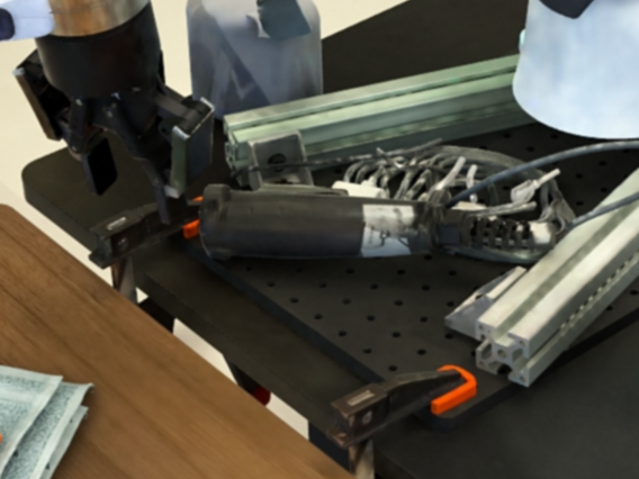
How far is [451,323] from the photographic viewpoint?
1482mm

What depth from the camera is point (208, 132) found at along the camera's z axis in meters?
1.38

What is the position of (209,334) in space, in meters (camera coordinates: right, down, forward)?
(-0.076, 0.066, 1.529)

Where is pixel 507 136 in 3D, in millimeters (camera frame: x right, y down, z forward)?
(143, -78, 1686)

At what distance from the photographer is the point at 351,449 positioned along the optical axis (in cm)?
139.7

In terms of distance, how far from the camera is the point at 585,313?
147.3 cm

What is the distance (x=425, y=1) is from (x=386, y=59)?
0.329 feet

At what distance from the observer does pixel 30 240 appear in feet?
5.32

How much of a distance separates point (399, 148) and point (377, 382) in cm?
26.7

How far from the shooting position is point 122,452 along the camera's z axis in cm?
142.4

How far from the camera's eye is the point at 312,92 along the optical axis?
1.70 m

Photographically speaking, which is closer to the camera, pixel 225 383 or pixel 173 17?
pixel 225 383

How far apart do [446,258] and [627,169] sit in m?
0.17

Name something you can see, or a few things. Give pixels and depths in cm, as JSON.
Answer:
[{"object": "dark grey cable", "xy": [397, 153], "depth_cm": 162.1}]

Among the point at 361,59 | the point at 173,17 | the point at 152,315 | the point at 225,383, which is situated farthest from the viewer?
the point at 173,17

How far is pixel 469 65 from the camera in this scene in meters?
1.69

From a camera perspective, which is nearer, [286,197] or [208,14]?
[286,197]

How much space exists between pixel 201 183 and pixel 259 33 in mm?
121
